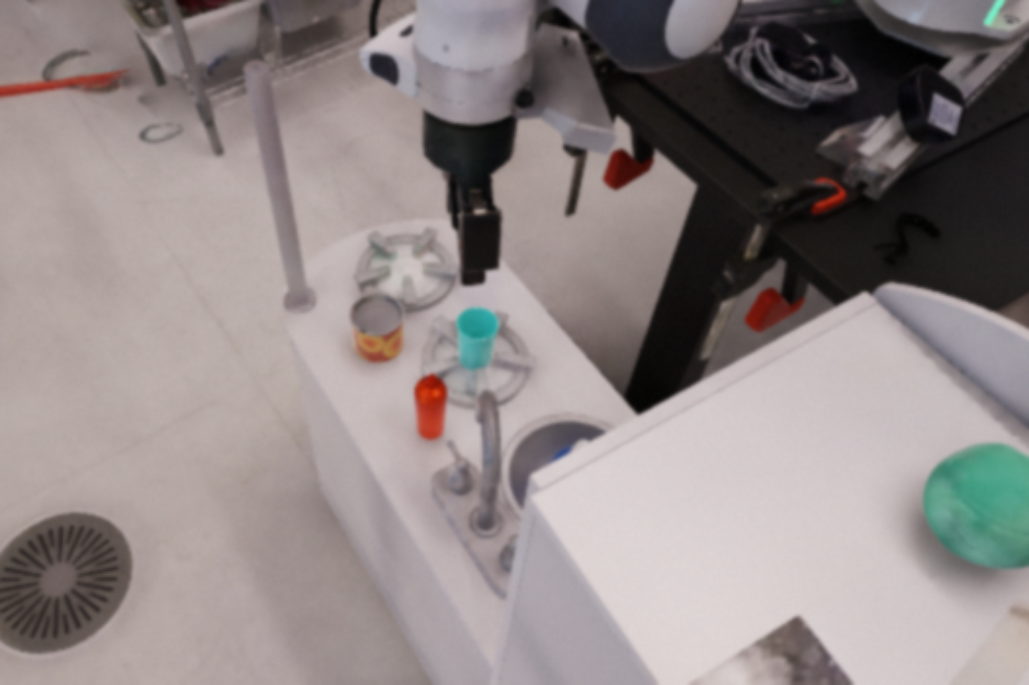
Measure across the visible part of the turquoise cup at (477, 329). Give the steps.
Real size ~ 7.1 cm
Endpoints: (477, 307), (477, 367)
Size in pixels = 367 - 307 = 60 px
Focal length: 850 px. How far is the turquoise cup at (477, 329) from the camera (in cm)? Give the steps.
Depth = focal length * real size / size in pixels = 850 * 7.1 / 60 = 100.6 cm
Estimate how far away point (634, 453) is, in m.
0.52
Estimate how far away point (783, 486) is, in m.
0.51
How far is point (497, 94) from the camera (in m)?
0.60
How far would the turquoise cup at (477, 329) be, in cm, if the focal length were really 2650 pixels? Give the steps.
Depth = focal length * real size / size in pixels = 2650 * 7.1 / 60 = 313.6 cm
